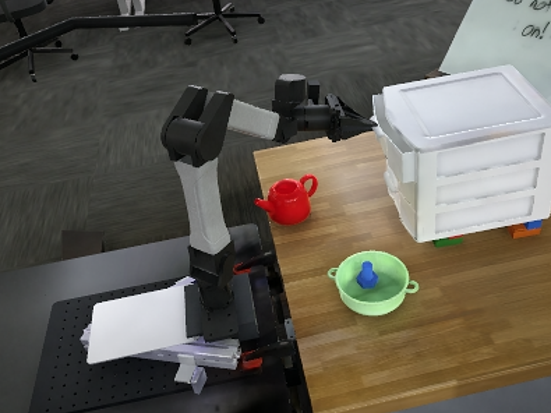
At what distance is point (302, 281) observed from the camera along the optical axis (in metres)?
1.341

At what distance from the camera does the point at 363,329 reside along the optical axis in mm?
1211

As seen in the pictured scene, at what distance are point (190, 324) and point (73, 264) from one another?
453mm

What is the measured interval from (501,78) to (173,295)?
88.0 cm

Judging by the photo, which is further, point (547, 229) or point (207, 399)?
point (547, 229)

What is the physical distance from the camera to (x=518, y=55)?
57.62 inches

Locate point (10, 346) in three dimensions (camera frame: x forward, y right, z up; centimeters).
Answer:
(129.8, -58.1, -30.7)

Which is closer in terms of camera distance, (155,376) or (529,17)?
(155,376)

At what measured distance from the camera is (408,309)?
1.237m

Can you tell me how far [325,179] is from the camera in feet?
5.334

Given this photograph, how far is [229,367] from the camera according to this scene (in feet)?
3.773

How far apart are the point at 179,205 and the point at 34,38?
1.496 meters

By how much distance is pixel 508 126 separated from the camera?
45.85 inches

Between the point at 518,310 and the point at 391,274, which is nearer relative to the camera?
the point at 518,310

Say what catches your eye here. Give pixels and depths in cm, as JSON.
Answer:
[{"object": "red teapot", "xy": [285, 207], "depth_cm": 145.6}, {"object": "green bowl", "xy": [391, 288], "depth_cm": 128.4}]

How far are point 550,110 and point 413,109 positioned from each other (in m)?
0.275

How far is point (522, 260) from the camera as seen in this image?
1297mm

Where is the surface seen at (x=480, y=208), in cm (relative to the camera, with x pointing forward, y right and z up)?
(128.1, 45.2, -0.5)
